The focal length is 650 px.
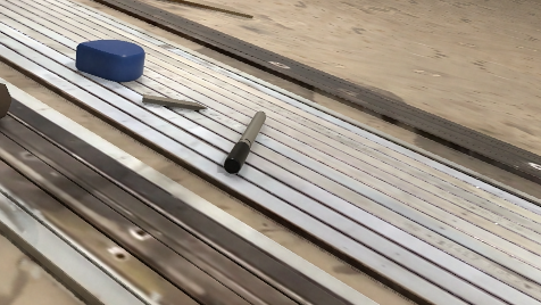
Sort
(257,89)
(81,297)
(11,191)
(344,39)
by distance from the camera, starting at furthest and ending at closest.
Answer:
(344,39) → (257,89) → (11,191) → (81,297)

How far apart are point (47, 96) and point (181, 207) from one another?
253 mm

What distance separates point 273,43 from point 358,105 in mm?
326

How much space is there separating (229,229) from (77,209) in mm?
103

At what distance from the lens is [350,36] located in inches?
50.93

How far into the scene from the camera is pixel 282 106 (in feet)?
2.403

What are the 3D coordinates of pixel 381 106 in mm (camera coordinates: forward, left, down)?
(820, -142, -59)

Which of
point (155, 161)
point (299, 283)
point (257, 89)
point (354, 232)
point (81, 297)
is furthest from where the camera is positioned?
point (257, 89)

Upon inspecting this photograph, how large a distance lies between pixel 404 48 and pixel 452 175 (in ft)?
2.287

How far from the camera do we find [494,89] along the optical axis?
110.7 centimetres

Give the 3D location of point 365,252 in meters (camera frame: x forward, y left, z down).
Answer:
(0.462, -0.068, 0.071)

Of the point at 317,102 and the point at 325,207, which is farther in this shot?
the point at 317,102

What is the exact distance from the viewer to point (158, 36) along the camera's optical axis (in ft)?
3.057

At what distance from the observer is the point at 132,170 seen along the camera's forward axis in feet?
1.691

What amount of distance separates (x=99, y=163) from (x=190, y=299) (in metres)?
0.179

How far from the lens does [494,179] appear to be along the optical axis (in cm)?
67.0

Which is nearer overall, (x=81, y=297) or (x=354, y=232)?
(x=81, y=297)

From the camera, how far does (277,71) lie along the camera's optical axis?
0.880m

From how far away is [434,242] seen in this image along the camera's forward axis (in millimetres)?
491

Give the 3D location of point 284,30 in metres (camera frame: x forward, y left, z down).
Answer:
(1.237, -0.027, -0.235)

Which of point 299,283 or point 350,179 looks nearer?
point 299,283

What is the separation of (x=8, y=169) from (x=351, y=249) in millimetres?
254

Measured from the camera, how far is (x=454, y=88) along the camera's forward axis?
106.4cm
